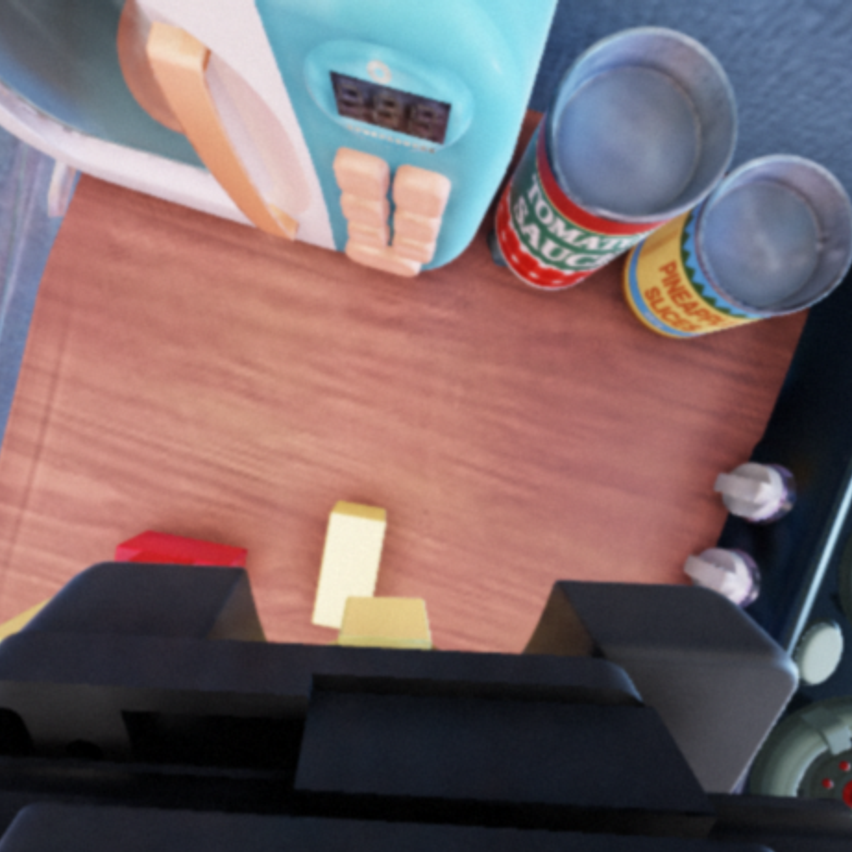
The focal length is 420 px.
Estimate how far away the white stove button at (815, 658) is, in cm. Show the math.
Physical span ≈ 2.8 cm
Edges: (805, 680), (832, 626)
Apparent span = √((832 - 805)² + (680 - 626)²) = 60 px
Distance = focal length · physical span / apparent span = 420 · 2.8 / 60 = 19.6 cm
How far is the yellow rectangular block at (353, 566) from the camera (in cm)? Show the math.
Physical span ≈ 2.9 cm
Edges: (321, 561), (377, 571)
Apparent span = √((377 - 321)² + (571 - 561)²) = 57 px
Distance = focal length · physical span / apparent span = 420 · 2.9 / 57 = 21.4 cm
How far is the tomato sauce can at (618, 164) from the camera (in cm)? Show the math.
Physical span ≈ 6.5 cm
Edges: (537, 124), (696, 203)
Apparent span = √((696 - 537)² + (203 - 124)²) = 178 px
Distance = focal length · physical span / apparent span = 420 · 6.5 / 178 = 15.3 cm
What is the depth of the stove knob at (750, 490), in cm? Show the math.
Physical span ≈ 2.8 cm
Edges: (740, 466), (761, 517)
Apparent span = √((761 - 740)² + (517 - 466)²) = 55 px
Distance = focal length · physical span / apparent span = 420 · 2.8 / 55 = 21.4 cm
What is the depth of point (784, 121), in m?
0.195
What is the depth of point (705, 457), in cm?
23.9
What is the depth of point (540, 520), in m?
0.244
